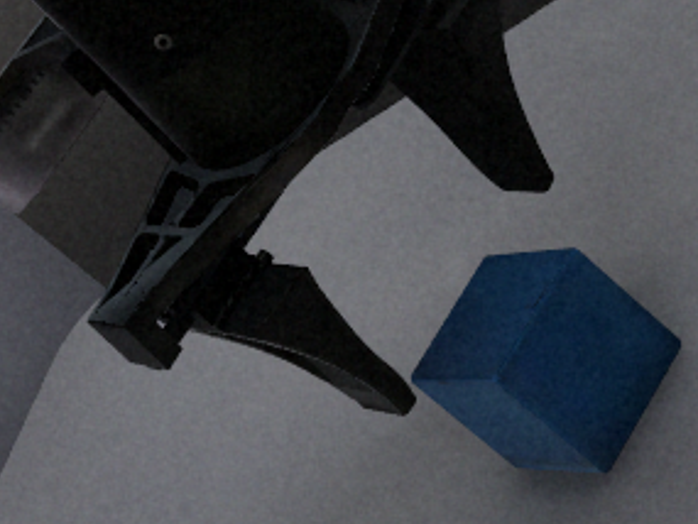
[request] What's the distance to the blue cube seen at (x=525, y=373) from the camera position in m? Format: JSON
[reply] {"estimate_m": 0.653}
[request] the depth at the spot at (x=420, y=351) in m? Format: JSON
[reply] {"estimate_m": 0.818}
[request] Depth reading at the spot at (x=633, y=461) in m? Format: JSON
[reply] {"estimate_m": 0.661}
[request] The spot at (x=535, y=224) or the spot at (x=91, y=505), which one's closer? Format: JSON
[reply] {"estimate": "spot at (x=535, y=224)"}
[request] Depth estimate for the spot at (x=581, y=282), please. In m, please. Format: JSON
[reply] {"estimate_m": 0.664}
[request] For this image, determine the depth of the spot at (x=285, y=121). In m, please. Format: JSON
[reply] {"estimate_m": 0.599}
[request] I'd like the distance from the camera to the spot at (x=317, y=373). In m, please. Format: JSON
[reply] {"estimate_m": 0.655}
[request] The blue cube seen at (x=525, y=373) and the spot at (x=91, y=505): distance in m? Format: JSON
[reply] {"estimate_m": 0.359}
